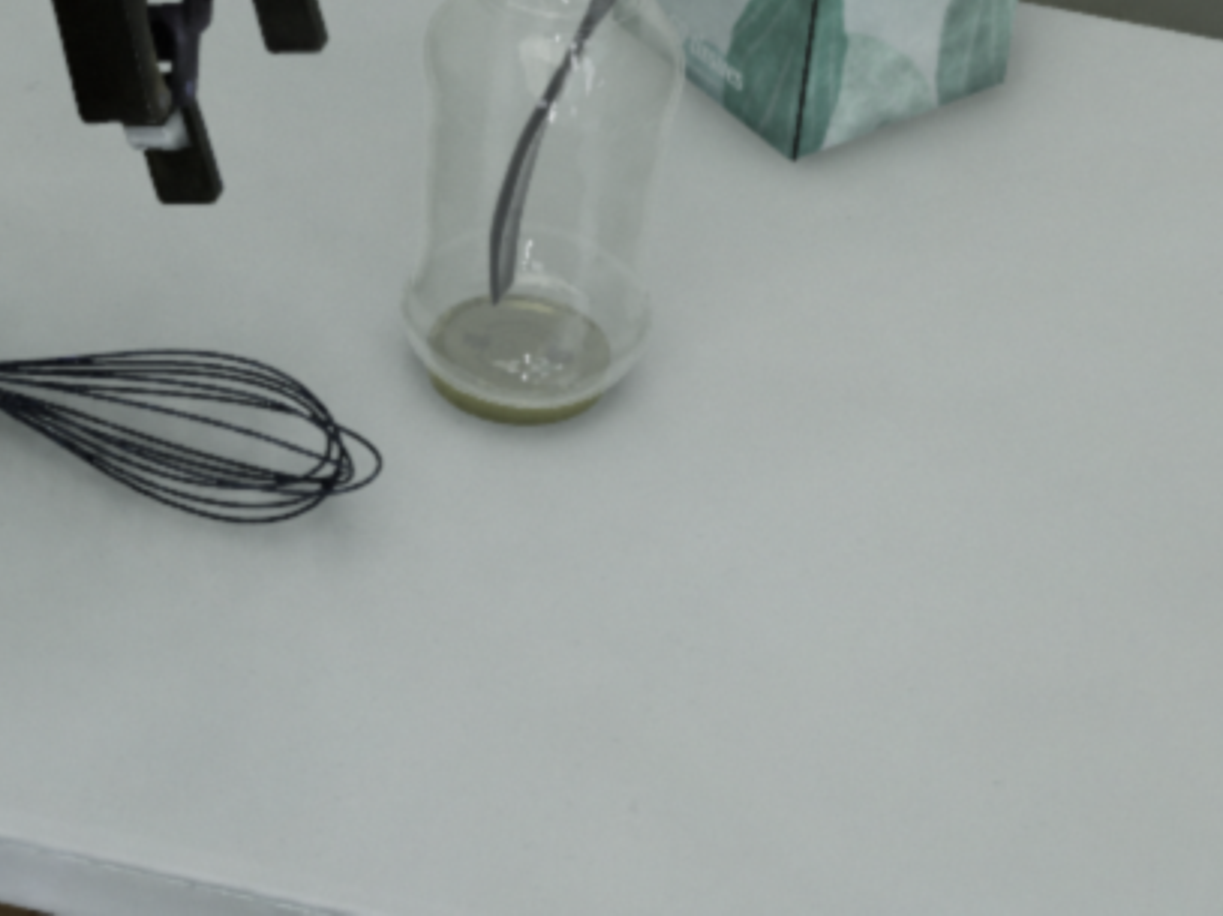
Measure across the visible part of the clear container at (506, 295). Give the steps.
Actual size ≈ 8.3 cm
Edges: (423, 142), (664, 163)
Size in the image = √((664 - 423)² + (163 - 142)²) = 242 px
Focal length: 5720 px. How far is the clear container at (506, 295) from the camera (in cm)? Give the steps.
Depth = focal length · actual size / size in the image = 5720 · 8.3 / 242 = 196.2 cm
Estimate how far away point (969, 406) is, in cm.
204.4
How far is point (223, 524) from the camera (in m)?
1.951
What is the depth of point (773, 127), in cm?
216.7
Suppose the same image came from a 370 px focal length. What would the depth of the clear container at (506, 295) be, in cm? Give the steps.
Depth = focal length · actual size / size in the image = 370 · 8.3 / 242 = 12.7 cm
